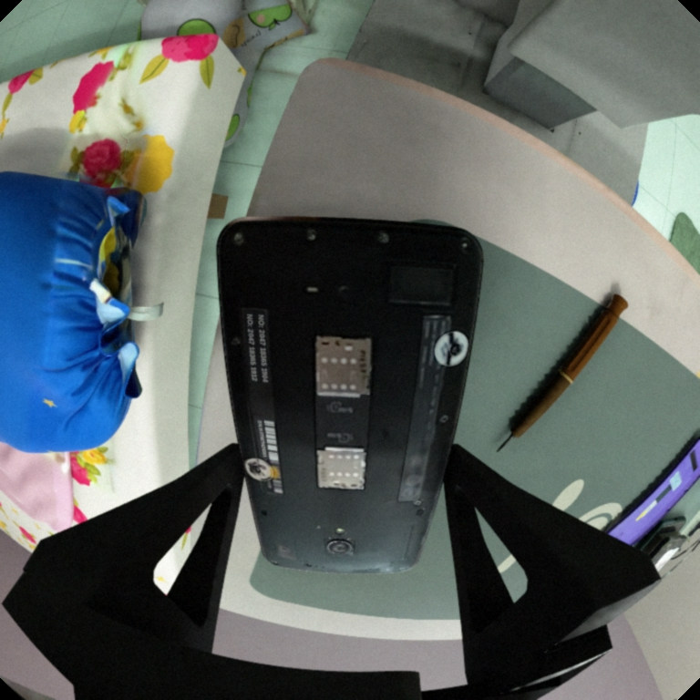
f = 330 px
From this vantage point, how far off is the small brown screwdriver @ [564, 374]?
Close to 5.1 inches.
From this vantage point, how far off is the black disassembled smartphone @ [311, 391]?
Close to 3.5 inches.
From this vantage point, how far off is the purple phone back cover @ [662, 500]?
Close to 7.1 inches.
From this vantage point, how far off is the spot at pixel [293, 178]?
Close to 4.4 inches.
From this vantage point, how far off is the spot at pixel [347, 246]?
Close to 3.0 inches.
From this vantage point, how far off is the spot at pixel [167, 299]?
Close to 12.7 inches.
